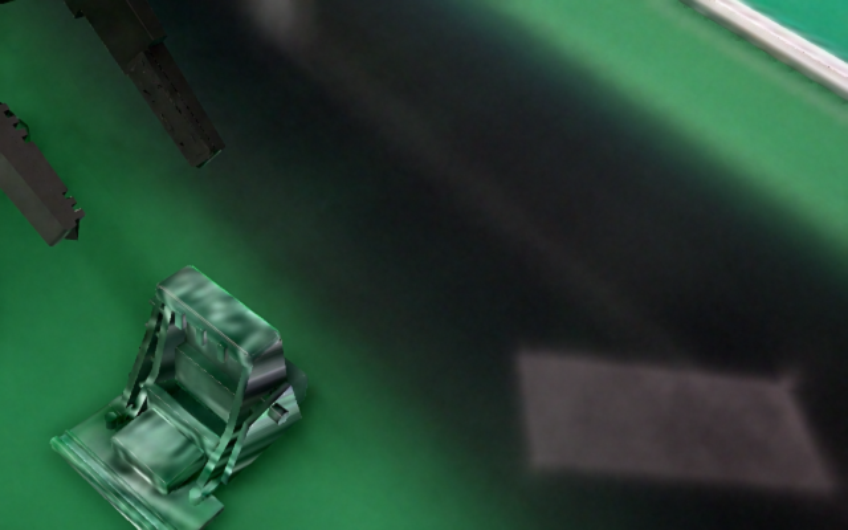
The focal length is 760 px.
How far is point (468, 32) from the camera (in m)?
0.52
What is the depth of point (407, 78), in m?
0.46
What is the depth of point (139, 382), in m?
0.26
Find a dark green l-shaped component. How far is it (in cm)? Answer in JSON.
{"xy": [248, 396], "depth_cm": 23.3}
